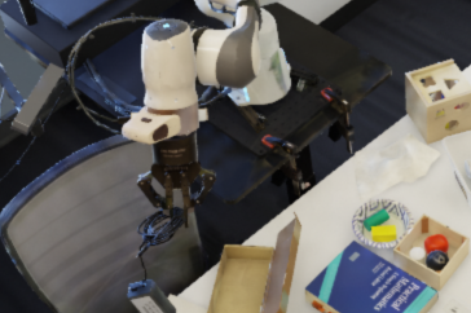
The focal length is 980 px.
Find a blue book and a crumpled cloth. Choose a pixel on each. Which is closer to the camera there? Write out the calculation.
Blue book: at (395, 296), depth: about 223.0 cm
Crumpled cloth: at (374, 172), depth: about 255.1 cm
Compare the depths: 223.0 < 255.1
Closer to the camera: blue book
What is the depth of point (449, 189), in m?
2.504
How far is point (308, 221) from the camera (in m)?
2.463
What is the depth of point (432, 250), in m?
2.319
